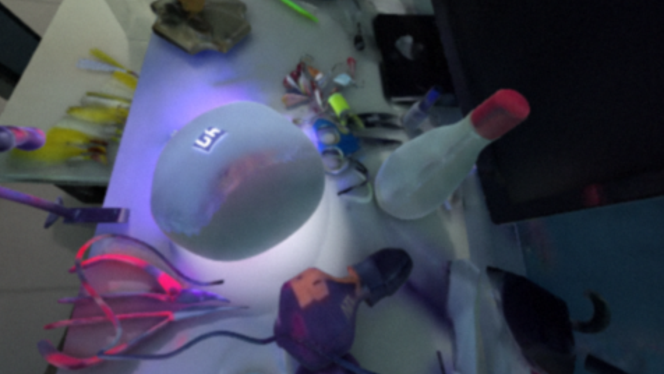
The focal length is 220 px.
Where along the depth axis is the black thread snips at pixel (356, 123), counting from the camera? I'd estimate 33.6 cm.
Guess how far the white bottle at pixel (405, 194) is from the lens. About 23.7 cm from the camera.
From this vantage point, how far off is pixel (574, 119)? It's about 16.1 cm away.
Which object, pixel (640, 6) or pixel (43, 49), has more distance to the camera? My answer is pixel (43, 49).
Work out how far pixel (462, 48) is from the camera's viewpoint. I'd estimate 26.3 cm.
